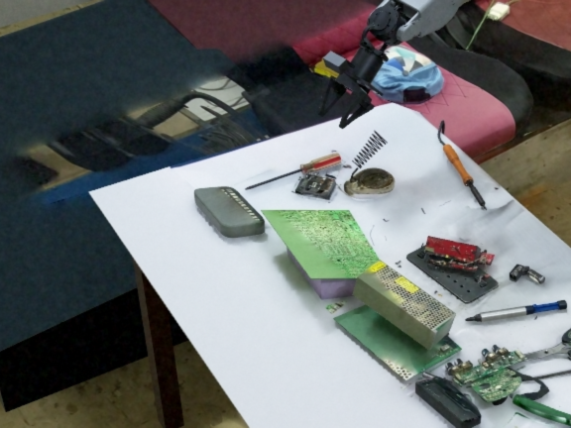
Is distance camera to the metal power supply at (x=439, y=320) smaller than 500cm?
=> yep
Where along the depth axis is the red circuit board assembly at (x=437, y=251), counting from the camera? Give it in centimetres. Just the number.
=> 253
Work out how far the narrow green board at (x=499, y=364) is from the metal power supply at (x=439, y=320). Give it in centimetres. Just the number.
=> 13
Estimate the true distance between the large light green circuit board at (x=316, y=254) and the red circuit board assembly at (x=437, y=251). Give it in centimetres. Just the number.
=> 23
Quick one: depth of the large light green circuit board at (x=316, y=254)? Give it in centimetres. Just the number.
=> 250
